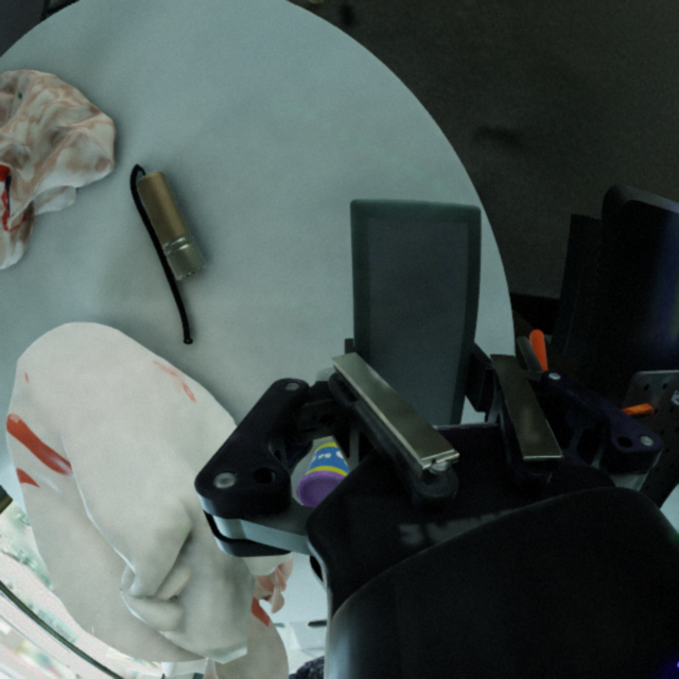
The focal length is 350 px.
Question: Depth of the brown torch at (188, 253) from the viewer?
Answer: 23.8 cm.

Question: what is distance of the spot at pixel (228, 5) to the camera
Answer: 18.1 cm.

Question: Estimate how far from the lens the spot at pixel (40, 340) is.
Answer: 22.6 cm.

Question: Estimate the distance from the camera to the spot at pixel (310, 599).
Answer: 43.8 cm.

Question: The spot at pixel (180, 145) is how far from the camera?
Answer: 22.9 cm.

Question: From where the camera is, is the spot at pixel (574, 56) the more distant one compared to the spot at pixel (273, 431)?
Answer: Yes.

